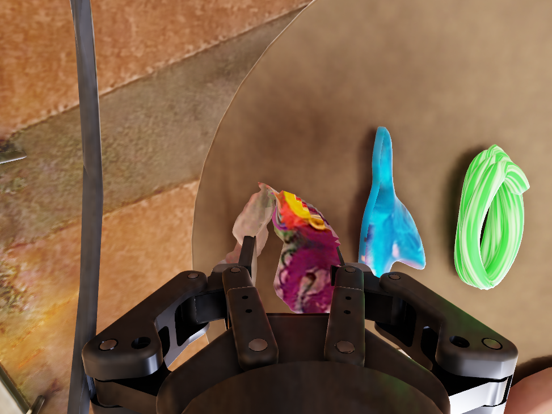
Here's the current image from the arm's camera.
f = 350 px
Q1. whether the spot at pixel (502, 339) is farther from the viewer than the green yarn skein near (486, 267)
(yes/no)
A1. No.

Q2. How far away from the viewer does the spot at pixel (430, 8) sit? Roughly is fine.
A2. About 22 cm.

Q3. Tell me the distance from the camera to the spot at pixel (416, 409). Roughly is fine.
A3. About 7 cm.

Q4. Quick check: how far is the spot at pixel (451, 101) from the green yarn skein near (486, 267)? Roughly is fine.
A4. About 12 cm.

